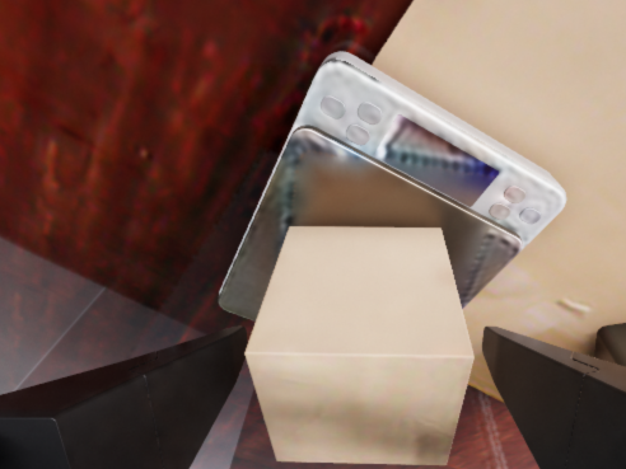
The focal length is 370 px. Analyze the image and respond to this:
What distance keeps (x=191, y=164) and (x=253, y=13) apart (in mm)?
67

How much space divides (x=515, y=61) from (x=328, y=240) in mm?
91

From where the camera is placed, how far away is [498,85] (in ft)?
0.408

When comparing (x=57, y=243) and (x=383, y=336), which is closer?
(x=383, y=336)

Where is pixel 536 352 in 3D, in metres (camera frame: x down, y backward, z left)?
(0.031, -0.091, -0.060)

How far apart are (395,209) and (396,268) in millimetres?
27

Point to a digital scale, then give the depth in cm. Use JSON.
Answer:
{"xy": [411, 155], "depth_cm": 12.6}

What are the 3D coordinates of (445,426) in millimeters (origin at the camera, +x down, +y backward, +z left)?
(59, -108, -41)

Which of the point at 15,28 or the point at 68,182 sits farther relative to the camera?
the point at 68,182

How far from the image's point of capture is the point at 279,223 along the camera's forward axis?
0.147 metres

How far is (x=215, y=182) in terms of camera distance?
17.2 centimetres

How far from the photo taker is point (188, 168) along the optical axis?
170mm

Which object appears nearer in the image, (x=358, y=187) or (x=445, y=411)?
(x=445, y=411)

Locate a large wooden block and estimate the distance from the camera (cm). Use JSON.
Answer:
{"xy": [351, 384], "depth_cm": 10.1}

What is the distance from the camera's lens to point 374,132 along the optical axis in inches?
4.88

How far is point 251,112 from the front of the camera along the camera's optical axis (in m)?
0.151

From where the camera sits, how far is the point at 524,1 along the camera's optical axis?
0.109 meters

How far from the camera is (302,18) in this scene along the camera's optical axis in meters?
0.128

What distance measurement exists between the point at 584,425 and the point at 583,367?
0.012 metres
